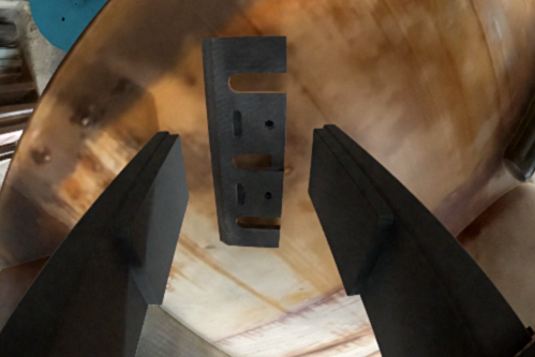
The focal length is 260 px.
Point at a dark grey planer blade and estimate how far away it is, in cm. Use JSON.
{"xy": [244, 113], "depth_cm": 8.1}
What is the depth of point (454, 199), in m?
0.106
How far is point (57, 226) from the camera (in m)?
0.111
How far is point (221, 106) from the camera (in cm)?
8.1
